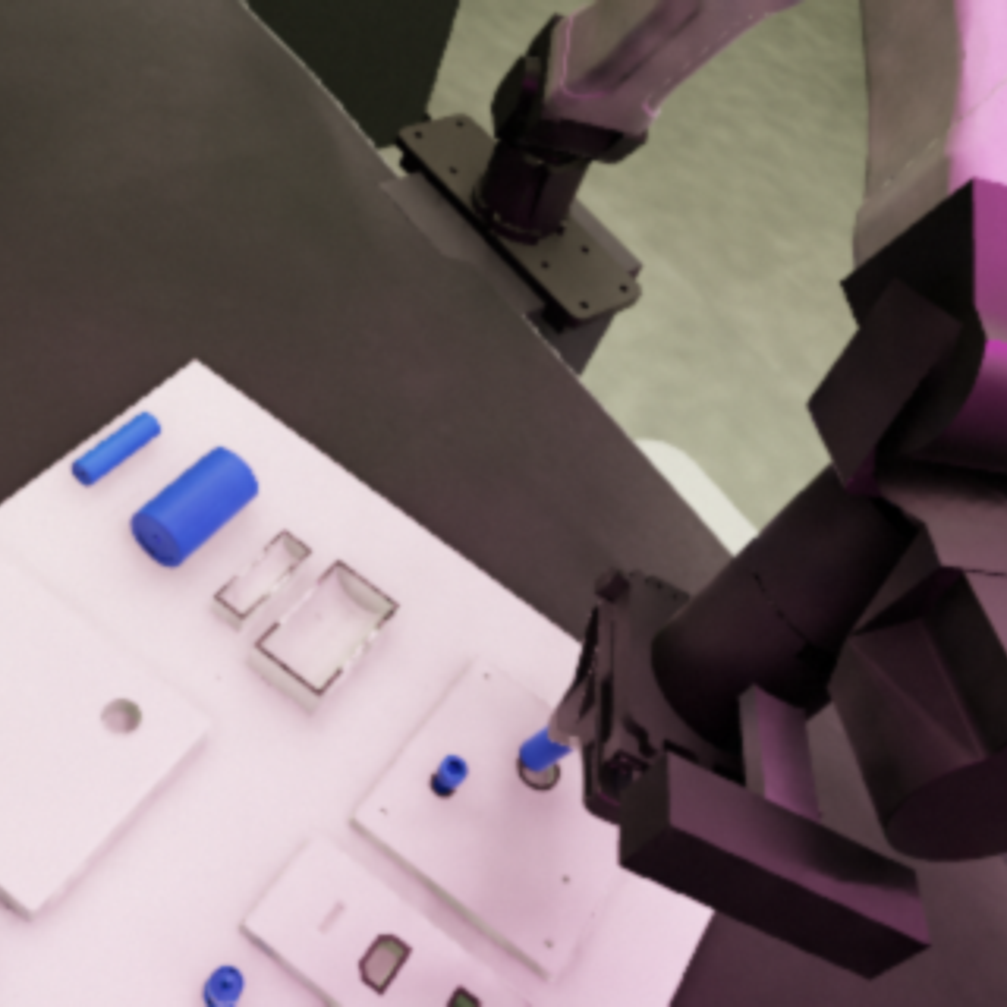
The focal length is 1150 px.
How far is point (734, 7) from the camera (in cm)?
51.6
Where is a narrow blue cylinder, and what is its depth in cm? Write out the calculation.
Pixel: (83, 470)
Opposite edges: (76, 478), (156, 418)
Apparent span = sqrt((156 - 76)^2 + (478 - 418)^2) = 100 px
True span ≈ 5.1 cm
Distance from the camera = focal length * true span / apparent span = 1150 * 5.1 / 100 = 58.6 cm
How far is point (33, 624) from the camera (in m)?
0.508
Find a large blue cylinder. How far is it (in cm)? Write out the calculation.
Pixel: (199, 498)
Opposite edges: (144, 550), (245, 460)
Apparent span = sqrt((245 - 144)^2 + (550 - 460)^2) = 135 px
True span ≈ 6.5 cm
Distance from the camera = focal length * true span / apparent span = 1150 * 6.5 / 135 = 55.4 cm
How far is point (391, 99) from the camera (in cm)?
193.9
